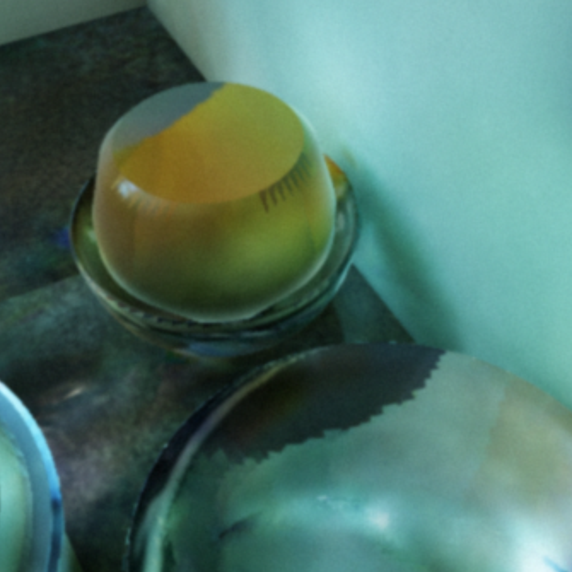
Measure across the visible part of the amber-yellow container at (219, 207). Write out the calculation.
True size ~ 15.1 cm
Edge pixels: (94, 202), (336, 202)
Size in pixels = 336 - 94 = 242 px
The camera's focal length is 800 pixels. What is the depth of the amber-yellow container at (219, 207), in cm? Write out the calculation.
Distance = focal length * true size / size in pixels = 800 * 15.1 / 242 = 49.9 cm
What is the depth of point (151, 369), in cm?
56.0
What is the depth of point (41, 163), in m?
0.709
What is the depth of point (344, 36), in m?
0.504
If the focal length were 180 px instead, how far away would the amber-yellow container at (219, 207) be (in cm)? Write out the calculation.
Distance = focal length * true size / size in pixels = 180 * 15.1 / 242 = 11.2 cm
